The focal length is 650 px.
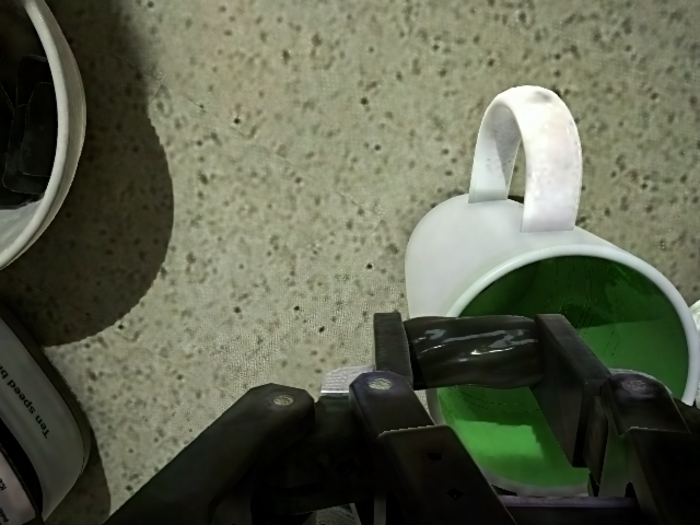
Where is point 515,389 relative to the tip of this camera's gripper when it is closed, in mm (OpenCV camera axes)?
(40, 32, 102)

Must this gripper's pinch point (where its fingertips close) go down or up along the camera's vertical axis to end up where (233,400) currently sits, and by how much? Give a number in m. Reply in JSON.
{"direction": "down", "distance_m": 0.056}

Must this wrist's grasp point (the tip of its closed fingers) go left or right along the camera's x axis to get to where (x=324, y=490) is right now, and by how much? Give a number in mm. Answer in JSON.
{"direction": "left", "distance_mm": 35}

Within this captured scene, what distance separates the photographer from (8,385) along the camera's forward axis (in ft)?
1.052

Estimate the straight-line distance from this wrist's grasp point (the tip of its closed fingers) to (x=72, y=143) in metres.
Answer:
0.174

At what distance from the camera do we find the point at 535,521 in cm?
9.3

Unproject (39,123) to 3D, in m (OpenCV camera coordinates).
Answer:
(-0.135, -0.061, 0.283)

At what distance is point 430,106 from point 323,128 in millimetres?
55

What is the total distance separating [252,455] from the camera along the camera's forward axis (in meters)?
0.103

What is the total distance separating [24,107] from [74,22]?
0.055 metres

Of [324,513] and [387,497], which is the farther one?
[324,513]

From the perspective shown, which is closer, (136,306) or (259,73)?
(259,73)

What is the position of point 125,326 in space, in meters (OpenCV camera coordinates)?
(-0.123, 0.035, 0.355)

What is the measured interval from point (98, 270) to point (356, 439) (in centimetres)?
26.6

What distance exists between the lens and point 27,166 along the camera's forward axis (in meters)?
0.286

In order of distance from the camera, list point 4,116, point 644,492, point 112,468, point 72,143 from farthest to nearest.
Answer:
1. point 112,468
2. point 4,116
3. point 72,143
4. point 644,492

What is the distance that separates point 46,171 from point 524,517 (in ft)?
0.866

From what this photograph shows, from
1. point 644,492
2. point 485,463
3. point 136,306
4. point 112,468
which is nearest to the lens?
point 644,492

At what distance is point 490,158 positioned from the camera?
26.9cm

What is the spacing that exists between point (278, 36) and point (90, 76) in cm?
9.5

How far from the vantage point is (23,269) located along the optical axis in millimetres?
347

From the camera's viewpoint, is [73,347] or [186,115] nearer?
[186,115]

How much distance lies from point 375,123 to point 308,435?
0.766 ft

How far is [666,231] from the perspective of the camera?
342 millimetres

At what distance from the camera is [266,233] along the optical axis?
34.2cm

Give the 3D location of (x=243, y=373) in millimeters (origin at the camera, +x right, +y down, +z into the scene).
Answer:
(-59, 62, 362)

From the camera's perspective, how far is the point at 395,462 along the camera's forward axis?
3.74 inches
